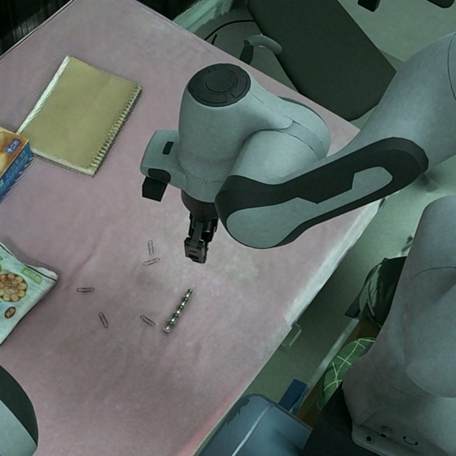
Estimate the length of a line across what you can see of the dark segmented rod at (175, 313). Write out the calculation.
True span: about 8.2 cm
Edges: (165, 331), (191, 289)
Span in pixels = sqrt((191 - 165)^2 + (331 - 289)^2) = 49 px
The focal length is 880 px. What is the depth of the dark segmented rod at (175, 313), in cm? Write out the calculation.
Depth = focal length * true span / span in pixels = 880 * 8.2 / 49 = 147.3 cm
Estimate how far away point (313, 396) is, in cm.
185.2
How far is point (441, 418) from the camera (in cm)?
120.9
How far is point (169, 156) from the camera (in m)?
1.09
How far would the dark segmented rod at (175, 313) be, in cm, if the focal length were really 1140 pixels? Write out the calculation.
Depth = focal length * true span / span in pixels = 1140 * 8.2 / 49 = 190.8 cm
